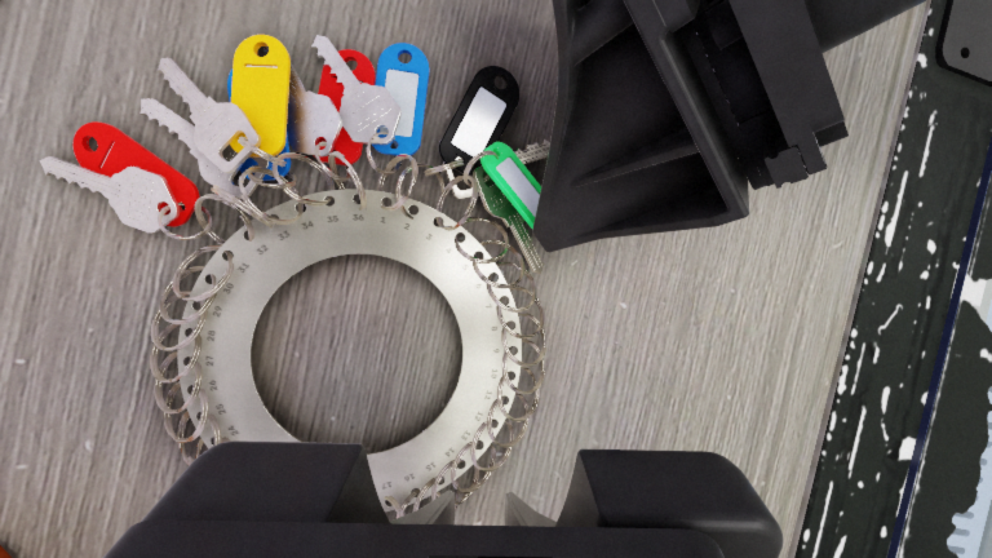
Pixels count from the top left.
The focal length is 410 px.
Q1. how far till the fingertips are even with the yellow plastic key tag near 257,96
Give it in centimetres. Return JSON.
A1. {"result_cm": 7.1}

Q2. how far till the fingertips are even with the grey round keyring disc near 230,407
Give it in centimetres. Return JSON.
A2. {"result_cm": 2.7}

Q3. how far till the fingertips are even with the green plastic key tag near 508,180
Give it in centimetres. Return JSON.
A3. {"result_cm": 6.7}

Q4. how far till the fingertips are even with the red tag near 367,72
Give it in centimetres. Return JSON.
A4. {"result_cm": 8.7}

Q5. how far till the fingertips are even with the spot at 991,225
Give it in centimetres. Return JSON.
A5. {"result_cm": 11.5}

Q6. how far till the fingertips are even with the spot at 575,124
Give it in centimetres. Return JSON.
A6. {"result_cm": 3.2}

